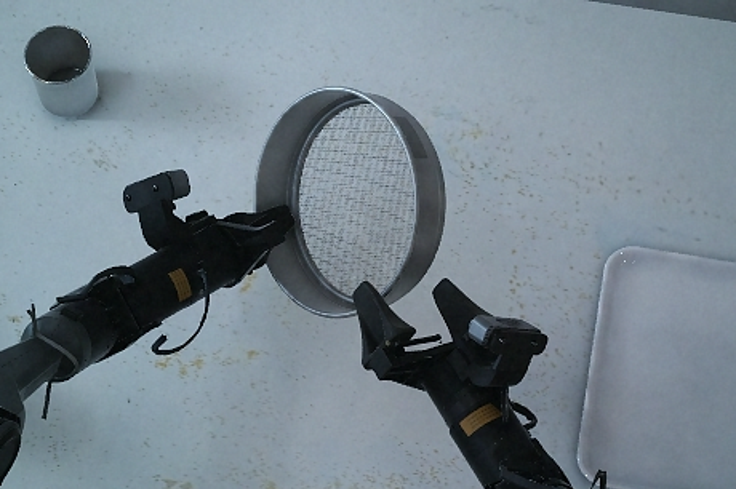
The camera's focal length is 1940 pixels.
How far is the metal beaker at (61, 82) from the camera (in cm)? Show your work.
True size ≈ 9.6 cm
Opposite edges: (53, 25), (67, 116)
Size in the image = √((67 - 53)² + (116 - 25)²) = 92 px
Distance = focal length · true size / size in the image = 1940 · 9.6 / 92 = 202.4 cm
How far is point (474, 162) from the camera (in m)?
2.033
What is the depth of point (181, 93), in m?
2.059
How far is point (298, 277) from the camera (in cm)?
181.6
